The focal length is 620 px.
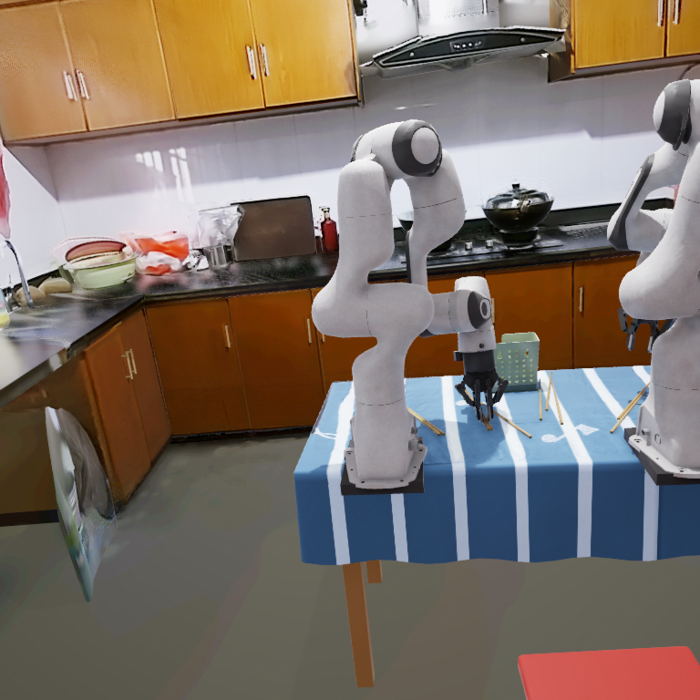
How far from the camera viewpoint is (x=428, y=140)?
46.45 inches

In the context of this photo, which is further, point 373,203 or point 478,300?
point 478,300

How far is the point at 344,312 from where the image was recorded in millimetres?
1260

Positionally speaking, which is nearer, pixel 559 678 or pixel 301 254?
pixel 559 678

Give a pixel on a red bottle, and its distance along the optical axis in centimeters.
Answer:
(327, 228), 323.4 centimeters

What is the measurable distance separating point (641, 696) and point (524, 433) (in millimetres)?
586

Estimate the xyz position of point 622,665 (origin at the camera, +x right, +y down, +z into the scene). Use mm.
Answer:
(467, 542, 1068)

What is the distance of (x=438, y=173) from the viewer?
1.281m

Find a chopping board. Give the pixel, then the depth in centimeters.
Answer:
[306,244], 329.1 centimeters

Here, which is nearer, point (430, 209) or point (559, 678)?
point (559, 678)

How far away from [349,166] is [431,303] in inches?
12.41

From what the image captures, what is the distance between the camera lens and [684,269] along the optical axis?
114.2 cm

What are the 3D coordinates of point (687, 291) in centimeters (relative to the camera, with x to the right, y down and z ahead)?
(63.1, -11.0, 116.3)

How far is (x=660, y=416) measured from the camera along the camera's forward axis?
49.51 inches

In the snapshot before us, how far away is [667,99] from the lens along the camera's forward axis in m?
1.095

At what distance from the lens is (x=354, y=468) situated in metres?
1.335

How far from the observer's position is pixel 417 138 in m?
1.171

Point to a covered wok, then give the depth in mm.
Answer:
[516,204], 2849 mm

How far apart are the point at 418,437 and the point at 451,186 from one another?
567 mm

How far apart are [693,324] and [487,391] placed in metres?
0.467
